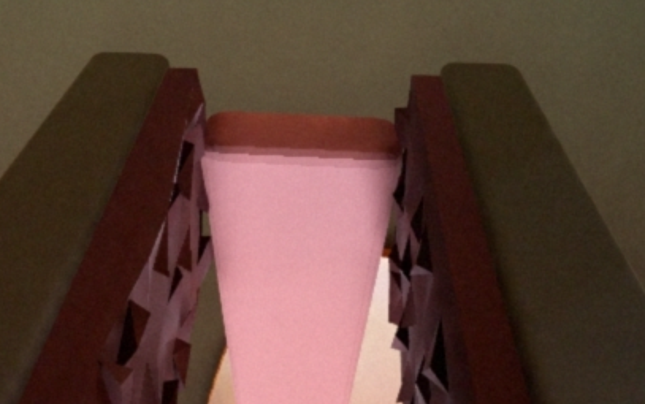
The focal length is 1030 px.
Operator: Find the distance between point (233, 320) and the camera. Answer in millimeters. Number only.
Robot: 77
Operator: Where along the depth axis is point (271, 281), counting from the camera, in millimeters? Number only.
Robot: 74
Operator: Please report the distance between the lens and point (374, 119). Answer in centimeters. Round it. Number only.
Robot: 7
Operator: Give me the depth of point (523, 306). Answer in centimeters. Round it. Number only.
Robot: 4
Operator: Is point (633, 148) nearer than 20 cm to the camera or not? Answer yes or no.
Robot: Yes.
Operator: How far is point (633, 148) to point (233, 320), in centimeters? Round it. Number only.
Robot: 8
